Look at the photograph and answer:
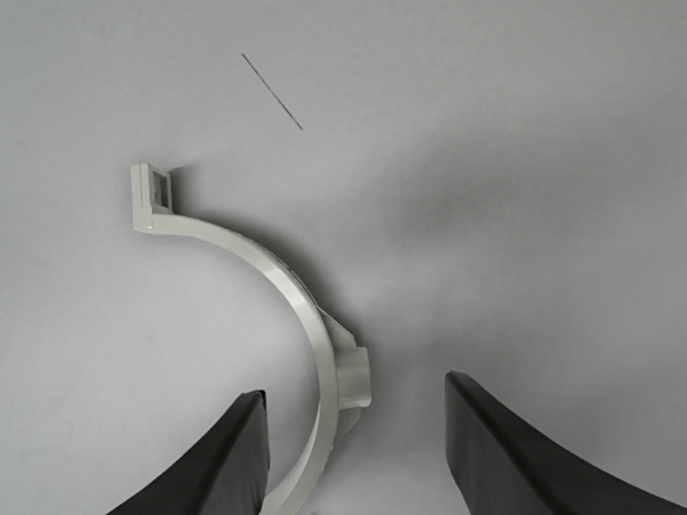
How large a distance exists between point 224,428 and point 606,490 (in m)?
0.07

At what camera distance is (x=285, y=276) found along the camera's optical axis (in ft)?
0.47

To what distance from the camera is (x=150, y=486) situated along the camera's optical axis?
0.08 metres

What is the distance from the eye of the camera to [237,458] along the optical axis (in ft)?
0.30

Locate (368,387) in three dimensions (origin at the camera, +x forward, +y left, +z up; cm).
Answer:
(14.4, -0.8, -4.1)

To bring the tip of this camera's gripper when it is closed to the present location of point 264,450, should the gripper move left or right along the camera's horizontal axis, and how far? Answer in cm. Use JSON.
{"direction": "left", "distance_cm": 2.3}

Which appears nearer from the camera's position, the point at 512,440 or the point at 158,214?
the point at 512,440

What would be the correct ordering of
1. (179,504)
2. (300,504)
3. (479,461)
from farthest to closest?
1. (300,504)
2. (479,461)
3. (179,504)

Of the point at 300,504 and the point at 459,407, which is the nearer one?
the point at 459,407

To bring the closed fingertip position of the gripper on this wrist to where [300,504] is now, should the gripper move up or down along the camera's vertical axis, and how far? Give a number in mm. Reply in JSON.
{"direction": "down", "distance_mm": 36}

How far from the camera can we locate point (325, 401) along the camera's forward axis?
0.465 feet

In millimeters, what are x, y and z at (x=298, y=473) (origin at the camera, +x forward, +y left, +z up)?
(147, 15, -70)

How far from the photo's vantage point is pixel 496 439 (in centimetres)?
8.8

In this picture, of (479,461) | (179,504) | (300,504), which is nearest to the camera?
(179,504)

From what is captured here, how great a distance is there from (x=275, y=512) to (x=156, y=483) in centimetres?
7.6

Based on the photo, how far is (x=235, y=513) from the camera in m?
0.09

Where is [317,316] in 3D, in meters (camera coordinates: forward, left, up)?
(0.142, 0.008, -0.018)

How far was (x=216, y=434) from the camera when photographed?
0.09 meters

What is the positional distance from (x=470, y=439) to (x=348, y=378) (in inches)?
1.94

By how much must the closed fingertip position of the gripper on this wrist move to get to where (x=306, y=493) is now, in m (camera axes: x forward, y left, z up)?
(0.020, 0.015, -0.033)

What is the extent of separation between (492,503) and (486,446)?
1.1 cm

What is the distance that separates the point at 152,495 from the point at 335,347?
0.268 feet

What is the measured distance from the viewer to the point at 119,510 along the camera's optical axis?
0.07 m

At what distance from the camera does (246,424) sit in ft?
0.33

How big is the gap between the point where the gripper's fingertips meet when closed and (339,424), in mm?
33

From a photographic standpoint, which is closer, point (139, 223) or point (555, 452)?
point (555, 452)

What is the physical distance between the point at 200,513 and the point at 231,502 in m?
0.02
